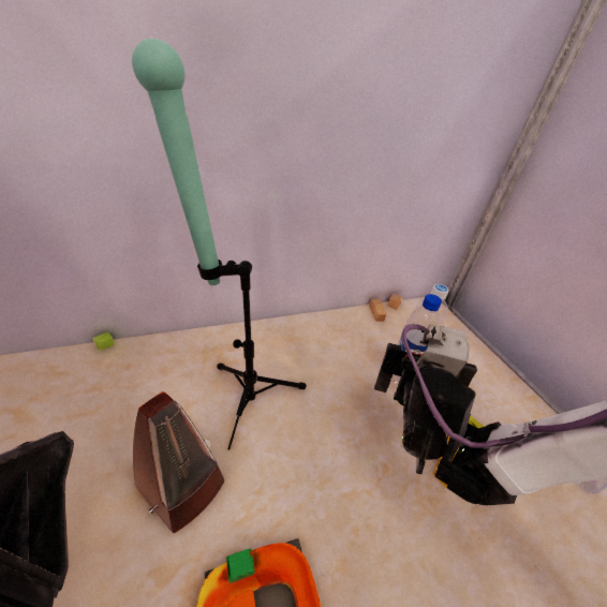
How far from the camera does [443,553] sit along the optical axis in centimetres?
46.5

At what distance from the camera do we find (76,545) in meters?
0.439

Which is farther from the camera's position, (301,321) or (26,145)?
(301,321)

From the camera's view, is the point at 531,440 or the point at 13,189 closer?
the point at 531,440

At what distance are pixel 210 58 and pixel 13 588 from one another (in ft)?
1.949

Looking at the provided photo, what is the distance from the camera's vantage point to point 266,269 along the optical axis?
0.747 meters

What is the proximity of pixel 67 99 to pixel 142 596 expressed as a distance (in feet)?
2.174

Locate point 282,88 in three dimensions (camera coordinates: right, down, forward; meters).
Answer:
(-0.034, -0.356, 0.538)

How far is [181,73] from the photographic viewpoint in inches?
12.65

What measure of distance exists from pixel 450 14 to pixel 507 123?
11.03 inches

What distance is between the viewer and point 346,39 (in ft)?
1.716

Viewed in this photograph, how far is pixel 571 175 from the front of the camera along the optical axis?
26.29 inches

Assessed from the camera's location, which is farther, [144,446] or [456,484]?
[144,446]

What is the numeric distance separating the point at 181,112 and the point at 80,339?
0.573 meters

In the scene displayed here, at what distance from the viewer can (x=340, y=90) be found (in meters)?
0.567

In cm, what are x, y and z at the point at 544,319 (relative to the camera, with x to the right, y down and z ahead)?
(57.5, 3.7, 75.7)

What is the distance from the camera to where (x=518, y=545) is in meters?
0.482
